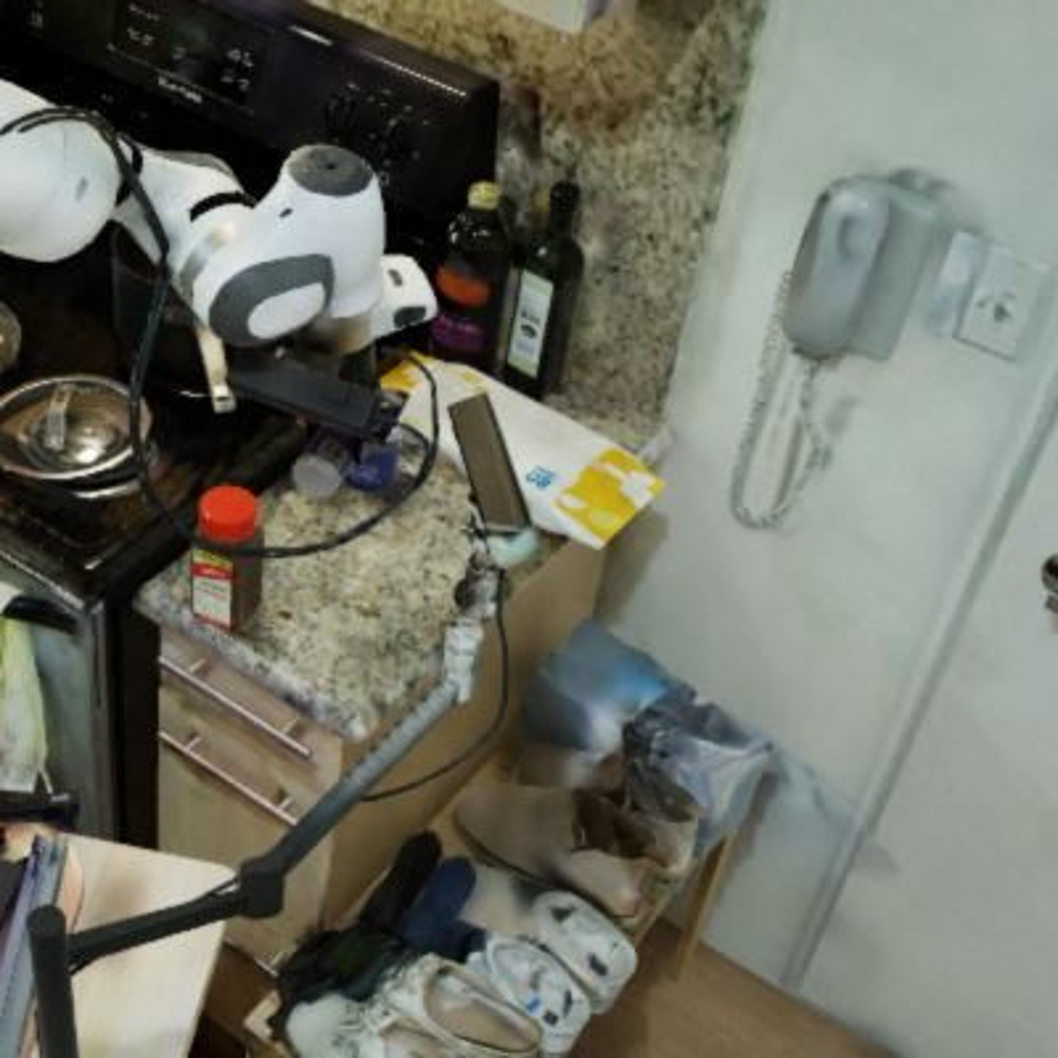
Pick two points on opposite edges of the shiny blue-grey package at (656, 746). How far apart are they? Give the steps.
True size ≈ 30.2 cm
Opposite edges: (529, 671), (750, 802)
Size in the image = √((750 − 529)² + (802 − 671)²) = 257 px
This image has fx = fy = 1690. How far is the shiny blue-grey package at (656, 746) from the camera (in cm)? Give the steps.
Distance from the camera = focal length × true size ÷ size in the image = 1690 × 30.2 ÷ 257 = 198.6 cm
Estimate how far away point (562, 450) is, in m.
1.84
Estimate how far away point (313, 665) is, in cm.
165.0
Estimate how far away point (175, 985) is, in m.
1.48
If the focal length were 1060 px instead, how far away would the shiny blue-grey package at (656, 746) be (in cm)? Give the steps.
Distance from the camera = focal length × true size ÷ size in the image = 1060 × 30.2 ÷ 257 = 124.6 cm
